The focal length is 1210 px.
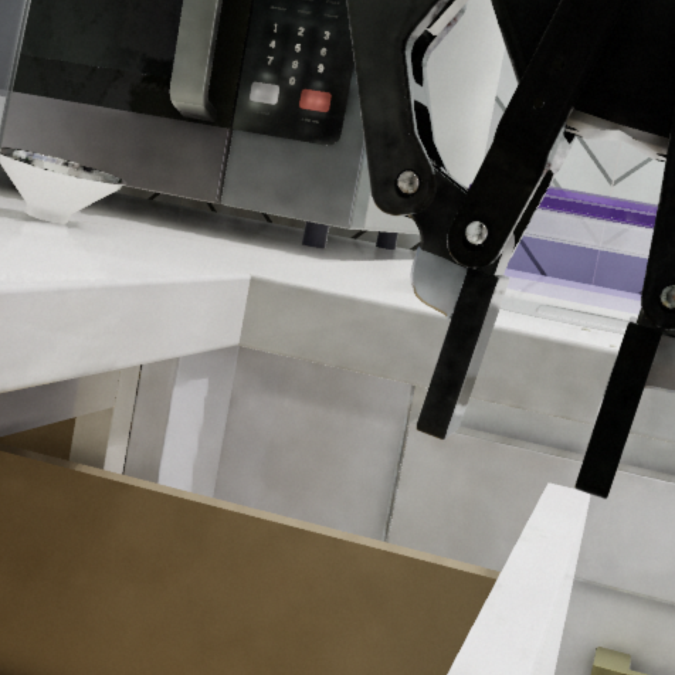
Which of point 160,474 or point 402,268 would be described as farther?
point 402,268

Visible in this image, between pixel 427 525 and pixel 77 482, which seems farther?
pixel 427 525

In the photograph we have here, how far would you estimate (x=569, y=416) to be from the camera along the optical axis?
22.80 inches

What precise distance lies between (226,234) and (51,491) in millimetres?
406

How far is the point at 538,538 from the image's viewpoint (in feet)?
1.454

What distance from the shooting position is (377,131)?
259mm

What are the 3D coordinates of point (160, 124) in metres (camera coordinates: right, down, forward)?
(-0.127, -0.153, 0.867)

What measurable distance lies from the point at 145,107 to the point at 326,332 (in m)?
0.334

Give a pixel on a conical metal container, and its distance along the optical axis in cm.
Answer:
[60,185], 69.6 cm

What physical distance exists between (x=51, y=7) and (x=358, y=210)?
0.278 metres

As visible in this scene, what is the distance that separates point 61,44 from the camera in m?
0.886

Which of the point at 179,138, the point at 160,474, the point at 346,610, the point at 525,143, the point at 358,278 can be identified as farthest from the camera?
the point at 179,138

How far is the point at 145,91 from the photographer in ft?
2.850

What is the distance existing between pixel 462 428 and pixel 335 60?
1.041ft

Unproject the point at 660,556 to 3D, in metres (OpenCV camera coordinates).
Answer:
(0.155, 0.105, 0.586)

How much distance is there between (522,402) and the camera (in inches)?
23.03

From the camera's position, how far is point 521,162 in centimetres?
25.1

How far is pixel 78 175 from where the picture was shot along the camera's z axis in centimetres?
75.8
